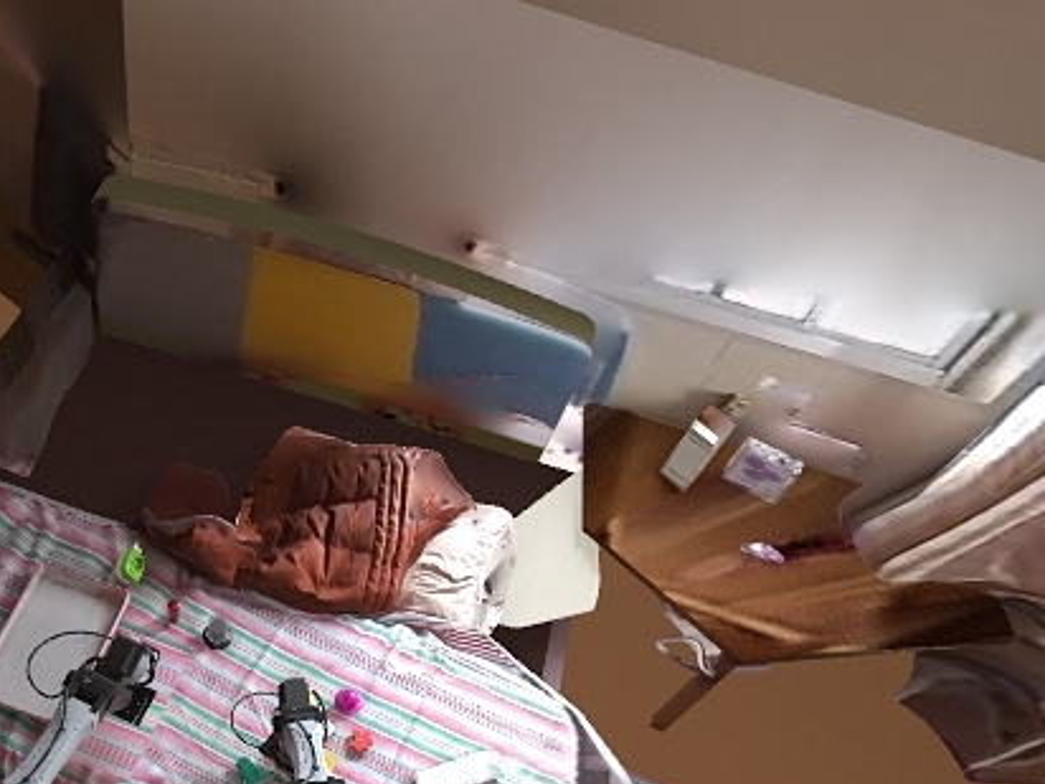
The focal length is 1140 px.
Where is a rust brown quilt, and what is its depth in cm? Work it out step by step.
Position in the image: (361, 549)
Endpoints: (241, 508), (428, 542)
Apparent size = sqrt((428 - 241)^2 + (542 - 508)^2) = 190 px
Physical size: about 40.8 cm
Distance from the camera = focal length * physical size / apparent size = 1140 * 40.8 / 190 = 244.8 cm
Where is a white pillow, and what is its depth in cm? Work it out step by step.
Position in the image: (485, 541)
Endpoints: (426, 548), (509, 577)
Apparent size = sqrt((509 - 426)^2 + (577 - 548)^2) = 88 px
Physical size: about 20.3 cm
Distance from the camera = focal length * physical size / apparent size = 1140 * 20.3 / 88 = 263.0 cm
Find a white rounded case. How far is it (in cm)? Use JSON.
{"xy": [457, 780], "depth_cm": 222.5}
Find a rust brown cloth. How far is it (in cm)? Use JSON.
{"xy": [191, 526], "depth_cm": 231.5}
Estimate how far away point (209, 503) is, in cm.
248.6
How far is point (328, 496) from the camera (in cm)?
244.1
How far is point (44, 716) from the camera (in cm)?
217.7
